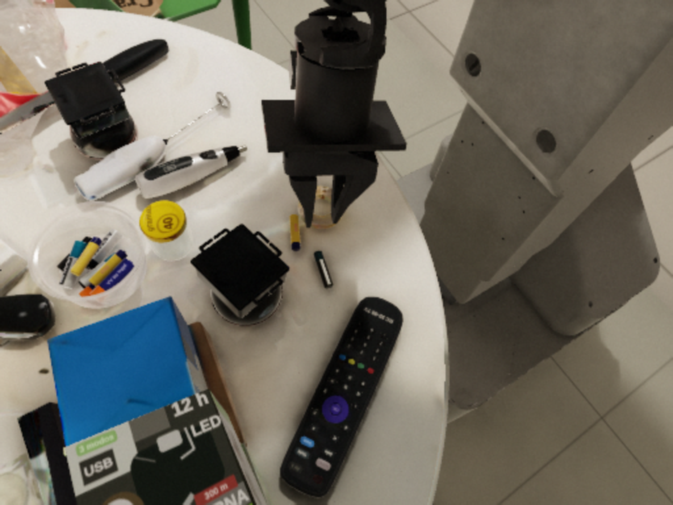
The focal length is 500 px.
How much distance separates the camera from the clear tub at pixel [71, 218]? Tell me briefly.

Around 19 inches.

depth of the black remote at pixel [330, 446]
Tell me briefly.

Roughly 17 inches.

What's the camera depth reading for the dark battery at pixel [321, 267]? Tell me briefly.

20 inches or so.

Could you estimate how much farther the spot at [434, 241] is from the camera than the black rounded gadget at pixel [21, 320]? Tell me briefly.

Something like 19 inches.

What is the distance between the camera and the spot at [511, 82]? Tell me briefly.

Depth: 20 inches.

